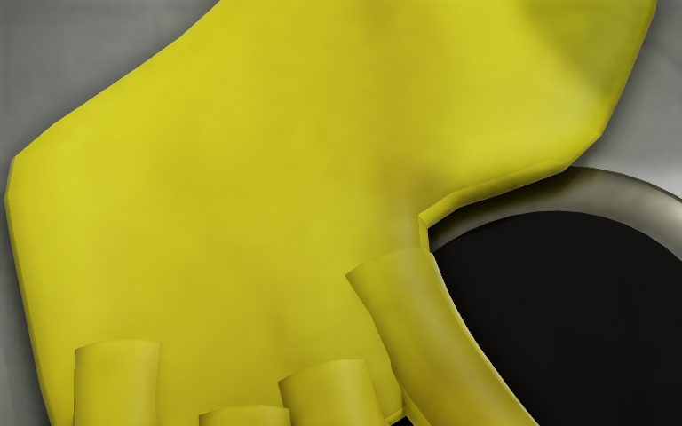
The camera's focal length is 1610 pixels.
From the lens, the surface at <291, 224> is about 35.2 centimetres away.
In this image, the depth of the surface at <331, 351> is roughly 33.5 centimetres.
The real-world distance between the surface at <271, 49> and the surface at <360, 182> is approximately 4.4 centimetres.
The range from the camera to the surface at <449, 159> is 35.7 centimetres.
